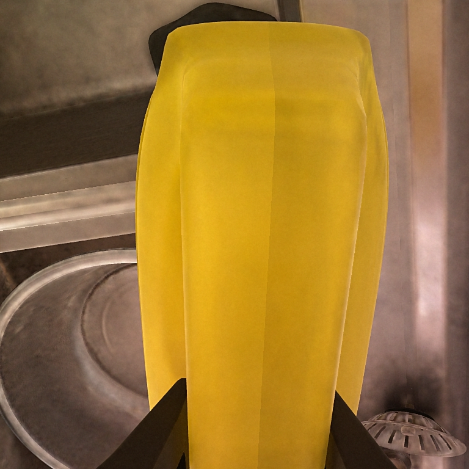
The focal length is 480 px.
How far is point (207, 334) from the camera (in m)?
0.07
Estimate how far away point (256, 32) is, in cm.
9.8
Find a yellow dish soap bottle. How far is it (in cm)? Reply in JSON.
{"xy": [308, 206], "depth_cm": 5.8}
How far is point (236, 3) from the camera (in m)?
0.45
